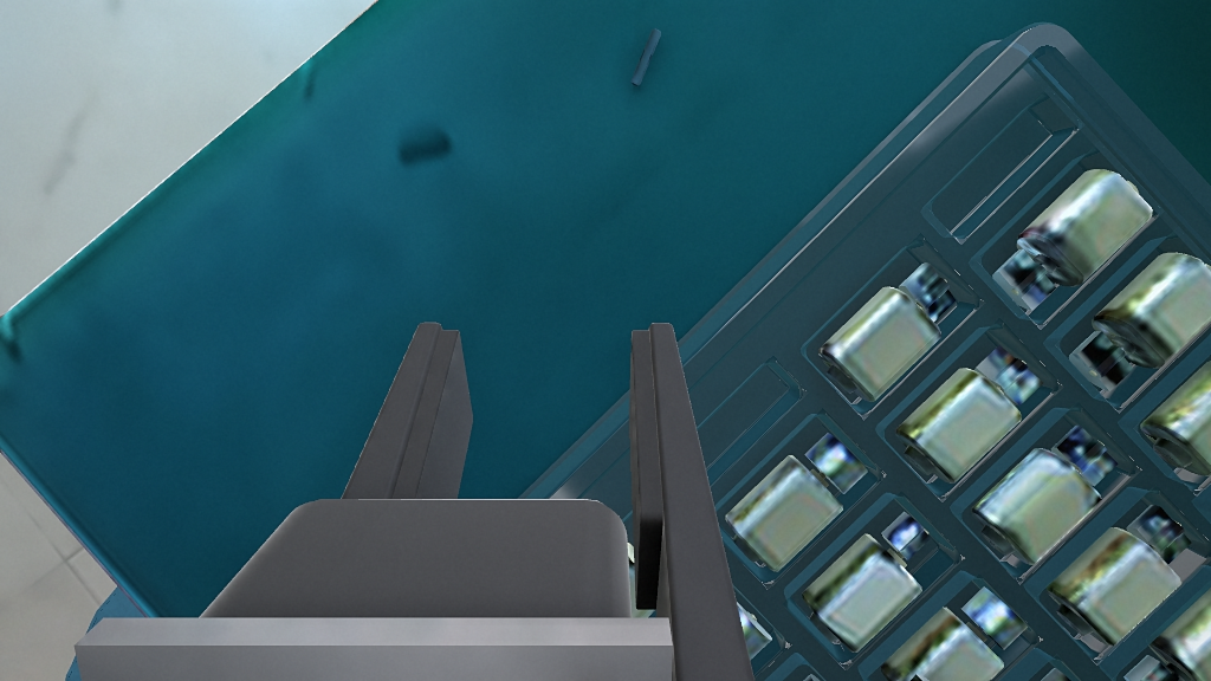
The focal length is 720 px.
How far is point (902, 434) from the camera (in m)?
0.194
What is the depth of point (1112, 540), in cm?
19.5
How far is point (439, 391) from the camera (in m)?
0.113
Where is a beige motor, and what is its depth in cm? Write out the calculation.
Position in the image: (1115, 563)
Edges: (1070, 625), (1180, 524)
Size in pixels = sqrt((1180 - 1070)^2 + (625 - 524)^2) = 149 px
True size ≈ 4.0 cm
Depth = focal length * true size / size in pixels = 720 * 4.0 / 149 = 19.3 cm
